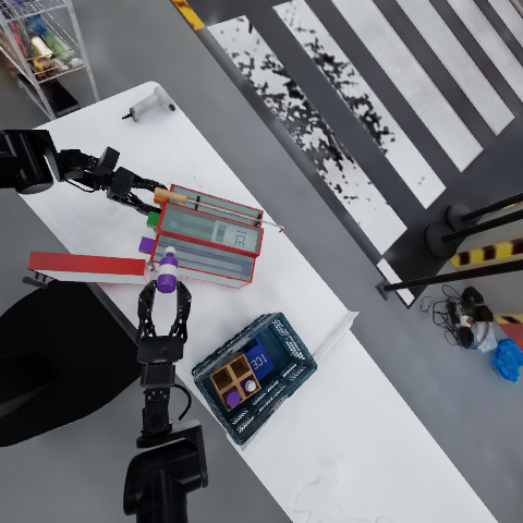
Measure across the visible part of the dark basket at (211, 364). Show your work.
True size ≈ 30.5 cm
Edges: (211, 410), (302, 341)
Size in pixels = √((302 - 211)² + (410 - 341)²) = 114 px
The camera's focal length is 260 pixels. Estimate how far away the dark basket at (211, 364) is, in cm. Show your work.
Distance from the camera = focal length · true size / size in pixels = 260 · 30.5 / 114 = 69.6 cm
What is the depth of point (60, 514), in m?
1.208
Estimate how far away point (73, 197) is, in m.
0.824
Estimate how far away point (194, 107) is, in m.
1.884
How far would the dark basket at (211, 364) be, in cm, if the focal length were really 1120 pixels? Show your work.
Distance from the camera = focal length · true size / size in pixels = 1120 · 30.5 / 114 = 299.6 cm
